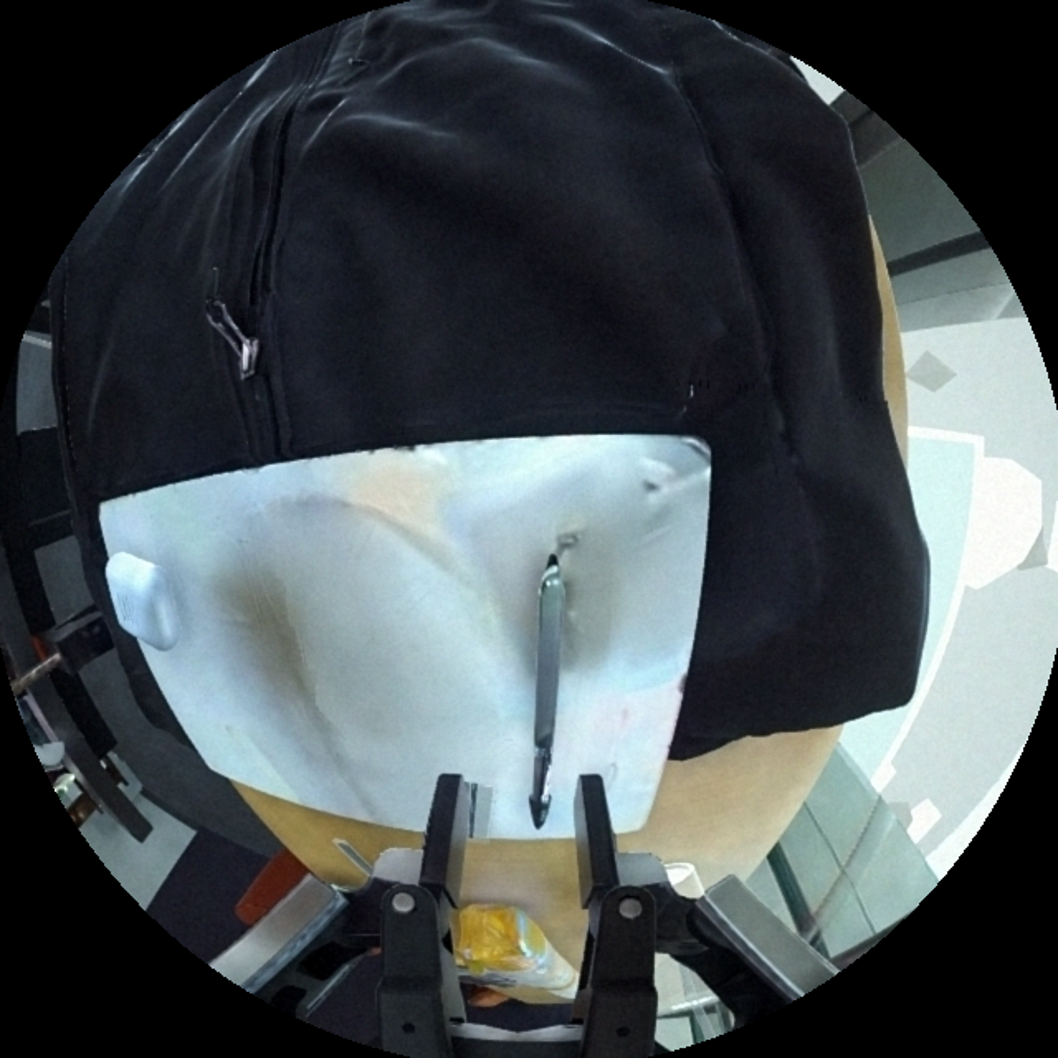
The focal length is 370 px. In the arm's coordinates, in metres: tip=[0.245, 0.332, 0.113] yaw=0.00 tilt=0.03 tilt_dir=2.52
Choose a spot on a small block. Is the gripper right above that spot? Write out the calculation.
Small block: pixel (126, 574)
Going straight down, the gripper lands at: (524, 718)
Error right in the picture ≈ -0.181 m
Error up in the picture ≈ 0.054 m
Picture right, in the arm's axes = (cos(yaw), sin(yaw)) = (cos(0.00), sin(0.00)) = (1.000, 0.000)
Picture up, in the arm's axes = (-sin(yaw), cos(yaw)) = (0.000, 1.000)
Move = error right · picture right + error up · picture up = -0.181 · (1.000, 0.000) + 0.054 · (0.000, 1.000) = (-0.181, 0.054) m
Target = tip + move = (0.245, 0.332) + (-0.181, 0.054) = (0.064, 0.386) m
Length of the move = √((-0.181)² + 0.054²) = 0.189 m
Lined up (within 0.02 m)? 0.189 ≥ 0.02, so no
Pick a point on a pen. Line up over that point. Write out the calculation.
Pen: pixel (543, 761)
Going straight down, the gripper lands at: (524, 718)
Error right in the picture ≈ 0.008 m
Error up in the picture ≈ -0.018 m
Picture right, in the arm's axes = (cos(yaw), sin(yaw)) = (cos(0.00), sin(0.00)) = (1.000, 0.000)
Picture up, in the arm's axes = (-sin(yaw), cos(yaw)) = (0.000, 1.000)
Move = error right · picture right + error up · picture up = 0.008 · (1.000, 0.000) + (-0.018) · (0.000, 1.000) = (0.008, -0.018) m
Target = tip + move = (0.245, 0.332) + (0.008, -0.018) = (0.253, 0.314) m
Length of the move = √(0.008² + (-0.018)²) = 0.01970 m
Lined up before the move (within 0.02 m)? 0.01970 < 0.02, so yes
